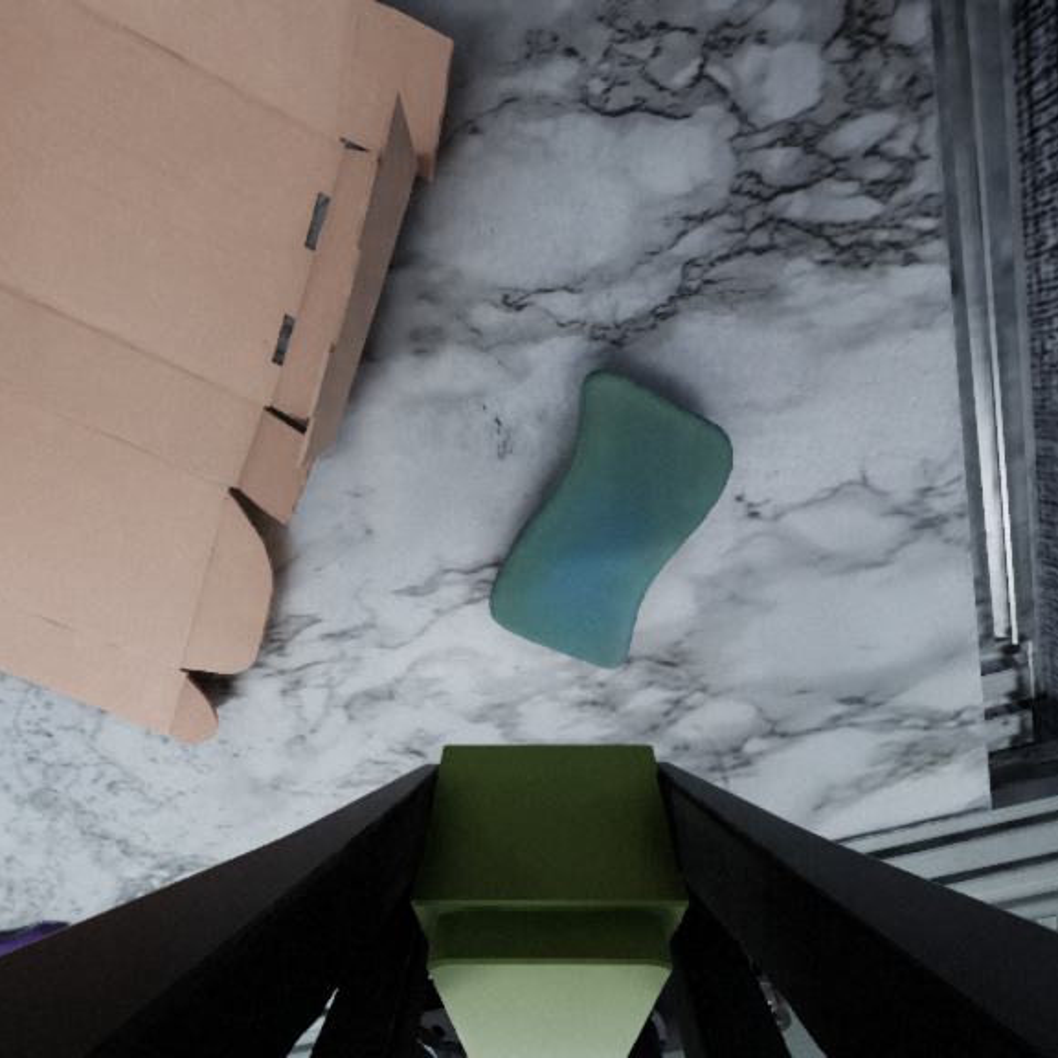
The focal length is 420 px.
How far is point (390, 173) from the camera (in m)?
0.108
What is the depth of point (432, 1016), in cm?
23.3
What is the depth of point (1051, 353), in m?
0.201
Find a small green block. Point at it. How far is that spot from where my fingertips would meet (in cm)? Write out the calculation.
Where the fingertips would meet: at (548, 802), depth ≈ 6.7 cm
Small green block: at (539, 939), depth ≈ 4.6 cm
Forward = object depth - fingertip depth = 4.6 - 6.7 = -2.1 cm
Right of the fingertips ≈ -0.1 cm
Down from the fingertips ≈ 0.1 cm
Straight-line distance = sqrt(forward^2 + right^2 + down^2) = sqrt((-2.1)^2 + (-0.1)^2 + 0.1^2) = 2.1 cm
